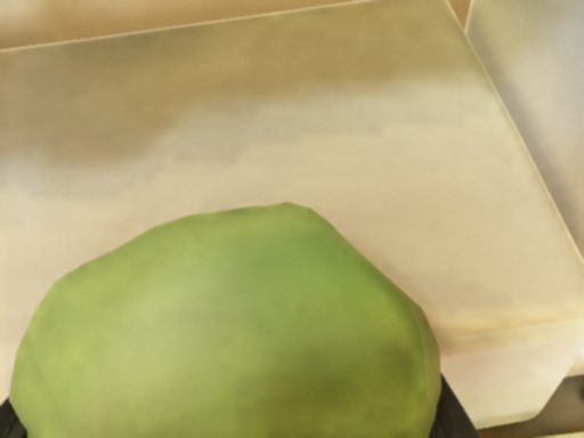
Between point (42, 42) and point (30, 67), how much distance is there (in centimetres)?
6.2

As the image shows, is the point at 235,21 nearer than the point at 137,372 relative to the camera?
No

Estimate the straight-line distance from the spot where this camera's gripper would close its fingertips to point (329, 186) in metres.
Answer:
0.09

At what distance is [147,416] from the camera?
9.3 centimetres

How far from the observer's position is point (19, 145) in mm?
214

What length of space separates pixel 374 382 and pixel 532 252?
99 millimetres

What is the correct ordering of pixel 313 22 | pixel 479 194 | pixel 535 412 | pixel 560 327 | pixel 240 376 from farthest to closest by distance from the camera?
pixel 313 22 → pixel 535 412 → pixel 479 194 → pixel 560 327 → pixel 240 376

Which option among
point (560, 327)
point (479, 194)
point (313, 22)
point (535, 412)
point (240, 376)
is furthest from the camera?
point (313, 22)

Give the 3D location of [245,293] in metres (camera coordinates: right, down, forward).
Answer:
(-0.007, 0.011, 0.102)

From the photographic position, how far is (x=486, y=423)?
21.9cm

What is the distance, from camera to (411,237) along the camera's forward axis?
18.7 cm

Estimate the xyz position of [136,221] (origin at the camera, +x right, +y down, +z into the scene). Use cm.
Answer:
(-4.4, 0.1, 19.5)

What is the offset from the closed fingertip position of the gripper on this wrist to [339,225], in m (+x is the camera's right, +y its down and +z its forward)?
(0.023, -0.029, 0.066)

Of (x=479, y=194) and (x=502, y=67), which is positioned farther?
(x=502, y=67)

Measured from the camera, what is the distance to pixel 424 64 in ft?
0.75

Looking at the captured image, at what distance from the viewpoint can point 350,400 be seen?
0.10 metres

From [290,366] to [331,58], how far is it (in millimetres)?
156

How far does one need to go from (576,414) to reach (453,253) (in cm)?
10.0

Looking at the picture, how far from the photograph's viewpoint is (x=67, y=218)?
197mm

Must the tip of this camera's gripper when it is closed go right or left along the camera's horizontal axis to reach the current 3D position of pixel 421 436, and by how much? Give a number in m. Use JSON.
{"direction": "right", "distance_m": 0.029}

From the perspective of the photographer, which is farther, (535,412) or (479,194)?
(535,412)

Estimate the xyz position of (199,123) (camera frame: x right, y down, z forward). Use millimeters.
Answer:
(-29, -30, 217)

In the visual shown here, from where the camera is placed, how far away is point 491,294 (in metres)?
0.17

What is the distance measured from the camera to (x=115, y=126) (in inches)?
8.57

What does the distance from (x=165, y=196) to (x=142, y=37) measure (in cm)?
7.4

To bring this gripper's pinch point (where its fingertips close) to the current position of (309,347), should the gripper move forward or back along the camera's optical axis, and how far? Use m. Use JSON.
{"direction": "back", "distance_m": 0.026}

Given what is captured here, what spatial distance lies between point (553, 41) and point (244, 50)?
0.328 ft
